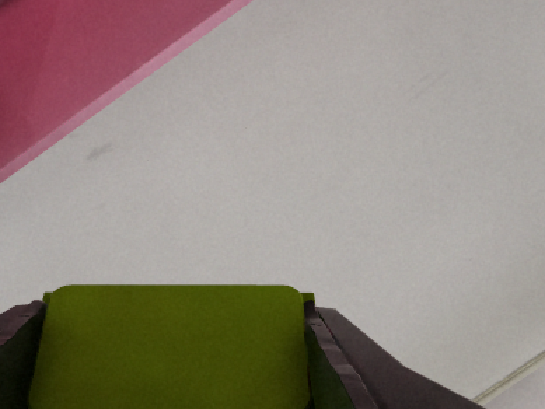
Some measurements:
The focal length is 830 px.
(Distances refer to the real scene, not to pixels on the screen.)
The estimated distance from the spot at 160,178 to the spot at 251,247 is 5.6 centimetres.
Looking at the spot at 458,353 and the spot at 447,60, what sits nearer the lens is the spot at 447,60.
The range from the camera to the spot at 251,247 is 33.7 centimetres.
